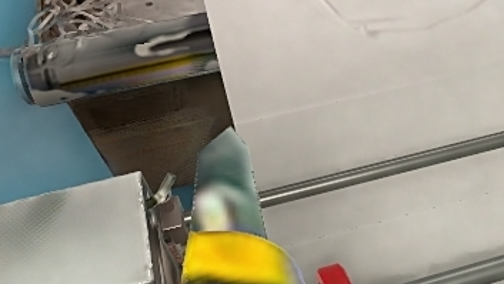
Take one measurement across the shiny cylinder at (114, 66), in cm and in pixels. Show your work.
Real span ~ 7.6 cm
Opposite edges: (107, 30), (119, 91)
Span in pixels = sqrt((119 - 107)**2 + (91 - 30)**2) = 62 px
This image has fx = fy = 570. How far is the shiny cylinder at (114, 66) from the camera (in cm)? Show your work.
Depth = focal length * real span / span in pixels = 570 * 7.6 / 62 = 69.9 cm
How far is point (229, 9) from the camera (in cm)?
44.6
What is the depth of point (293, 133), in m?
0.380
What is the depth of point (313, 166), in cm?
36.7
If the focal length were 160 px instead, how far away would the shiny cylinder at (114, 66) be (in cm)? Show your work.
Depth = focal length * real span / span in pixels = 160 * 7.6 / 62 = 19.6 cm
